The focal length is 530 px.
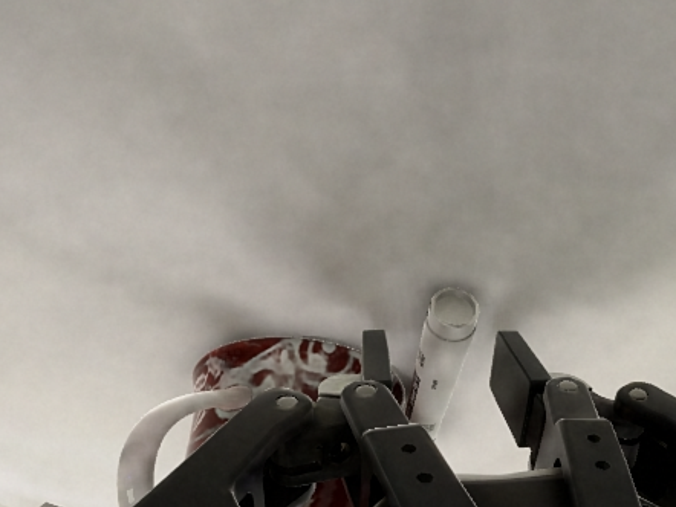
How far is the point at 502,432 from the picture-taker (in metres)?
0.256

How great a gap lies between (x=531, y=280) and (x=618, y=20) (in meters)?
0.089

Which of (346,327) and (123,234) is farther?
(346,327)

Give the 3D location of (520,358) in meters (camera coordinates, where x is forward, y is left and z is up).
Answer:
(0.142, -0.052, -0.030)

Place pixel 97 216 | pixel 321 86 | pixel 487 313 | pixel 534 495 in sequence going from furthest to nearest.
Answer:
pixel 487 313, pixel 97 216, pixel 321 86, pixel 534 495

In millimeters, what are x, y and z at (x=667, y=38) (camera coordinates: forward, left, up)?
(96, -74, 49)

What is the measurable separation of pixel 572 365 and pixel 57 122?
207mm

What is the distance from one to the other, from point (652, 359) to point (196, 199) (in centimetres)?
19.6

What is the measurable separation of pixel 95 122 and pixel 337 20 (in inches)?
2.65

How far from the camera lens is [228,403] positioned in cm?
16.8

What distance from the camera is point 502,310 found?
17.4cm

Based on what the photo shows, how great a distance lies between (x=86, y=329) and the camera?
19.8 centimetres

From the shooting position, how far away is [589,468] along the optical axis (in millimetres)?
82

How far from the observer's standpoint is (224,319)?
185mm

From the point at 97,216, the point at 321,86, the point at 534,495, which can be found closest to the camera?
the point at 534,495

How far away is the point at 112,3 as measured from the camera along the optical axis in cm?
9.9

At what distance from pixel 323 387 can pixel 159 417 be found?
0.048 metres

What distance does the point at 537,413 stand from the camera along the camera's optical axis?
0.412 ft

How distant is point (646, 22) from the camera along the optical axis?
94mm

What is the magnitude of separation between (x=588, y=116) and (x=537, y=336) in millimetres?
97

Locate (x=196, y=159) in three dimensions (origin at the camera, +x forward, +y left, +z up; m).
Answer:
(0.131, 0.037, 0.024)

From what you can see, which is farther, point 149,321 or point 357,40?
point 149,321

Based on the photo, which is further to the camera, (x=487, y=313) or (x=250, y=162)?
(x=487, y=313)
